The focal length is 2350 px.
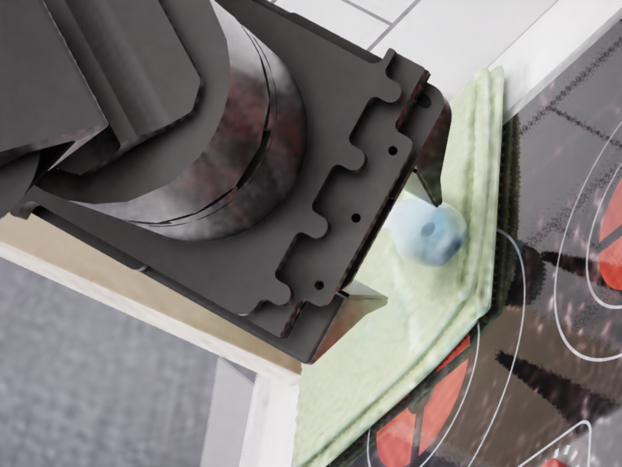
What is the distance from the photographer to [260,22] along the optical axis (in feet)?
2.022

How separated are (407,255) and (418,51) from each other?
96mm

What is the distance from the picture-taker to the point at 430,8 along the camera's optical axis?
2.505 feet

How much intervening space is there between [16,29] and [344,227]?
6.14 inches

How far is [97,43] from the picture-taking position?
509mm

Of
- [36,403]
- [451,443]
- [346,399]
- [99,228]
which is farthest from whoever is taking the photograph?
[36,403]

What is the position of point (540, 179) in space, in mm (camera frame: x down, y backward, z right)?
(-16, -697, 68)

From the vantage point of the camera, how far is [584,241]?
0.654 m

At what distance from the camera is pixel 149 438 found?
916 millimetres

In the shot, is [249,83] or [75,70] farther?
[249,83]

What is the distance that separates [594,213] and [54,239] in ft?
0.670

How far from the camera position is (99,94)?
50.4 cm

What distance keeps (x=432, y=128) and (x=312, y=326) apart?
2.45 inches

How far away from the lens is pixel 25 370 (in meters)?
0.901

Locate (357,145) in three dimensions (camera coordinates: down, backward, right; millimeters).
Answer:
(-23, -615, 12)

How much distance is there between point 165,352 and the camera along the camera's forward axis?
0.941 meters

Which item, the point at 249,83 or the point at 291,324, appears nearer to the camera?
the point at 249,83

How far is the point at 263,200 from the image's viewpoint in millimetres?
593

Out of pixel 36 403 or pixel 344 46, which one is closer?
pixel 344 46

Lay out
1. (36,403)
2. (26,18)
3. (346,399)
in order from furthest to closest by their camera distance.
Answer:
(36,403) → (346,399) → (26,18)

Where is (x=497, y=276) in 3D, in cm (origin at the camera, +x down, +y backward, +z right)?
(1.3, -69.5, 5.5)

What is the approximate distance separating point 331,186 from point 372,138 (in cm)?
1.6
